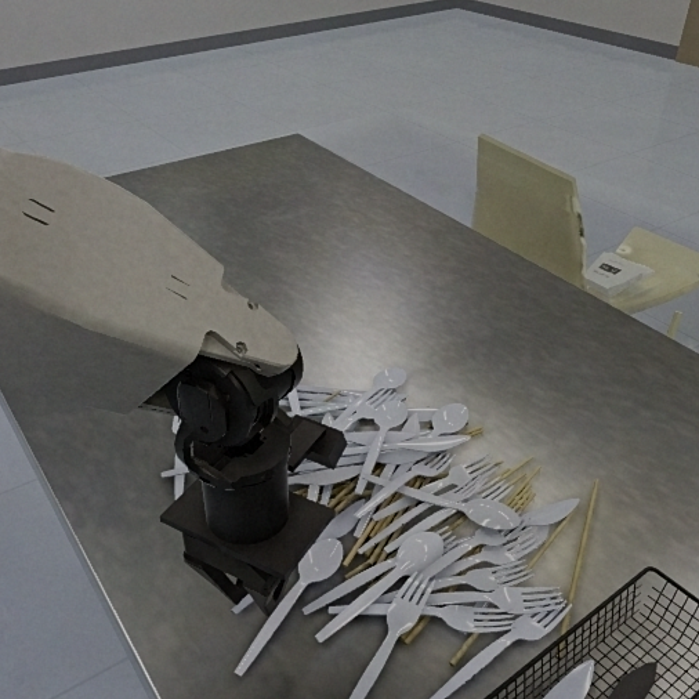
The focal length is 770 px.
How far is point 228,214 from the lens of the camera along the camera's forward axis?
1291mm

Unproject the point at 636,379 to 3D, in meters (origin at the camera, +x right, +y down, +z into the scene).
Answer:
(0.347, 0.036, 0.926)

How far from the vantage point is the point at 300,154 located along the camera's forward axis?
1527mm

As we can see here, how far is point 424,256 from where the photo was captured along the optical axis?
3.870ft

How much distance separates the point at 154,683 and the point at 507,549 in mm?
327

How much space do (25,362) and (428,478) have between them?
1.526 feet

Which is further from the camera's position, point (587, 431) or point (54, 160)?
point (587, 431)

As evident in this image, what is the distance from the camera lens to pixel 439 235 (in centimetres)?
123.9

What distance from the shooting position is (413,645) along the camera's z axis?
0.618 m

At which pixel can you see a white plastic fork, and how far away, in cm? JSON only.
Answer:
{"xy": [460, 615], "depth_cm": 63.6}

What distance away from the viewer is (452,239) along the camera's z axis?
4.027ft

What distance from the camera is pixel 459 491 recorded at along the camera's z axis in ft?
2.465

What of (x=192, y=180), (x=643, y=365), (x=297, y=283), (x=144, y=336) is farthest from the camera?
(x=192, y=180)

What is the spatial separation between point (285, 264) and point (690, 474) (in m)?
0.631

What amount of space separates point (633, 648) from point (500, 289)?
0.585 m

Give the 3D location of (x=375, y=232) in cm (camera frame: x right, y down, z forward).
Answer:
(4.1, -18.8, 124.4)

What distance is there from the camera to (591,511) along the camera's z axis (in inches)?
29.09

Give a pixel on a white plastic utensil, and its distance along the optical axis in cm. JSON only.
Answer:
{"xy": [482, 536], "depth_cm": 70.0}

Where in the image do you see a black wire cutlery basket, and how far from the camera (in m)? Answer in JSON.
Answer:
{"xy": [625, 695], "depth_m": 0.580}

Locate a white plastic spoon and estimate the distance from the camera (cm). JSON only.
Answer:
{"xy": [322, 556], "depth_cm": 69.1}

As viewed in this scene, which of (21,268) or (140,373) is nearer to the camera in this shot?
(21,268)
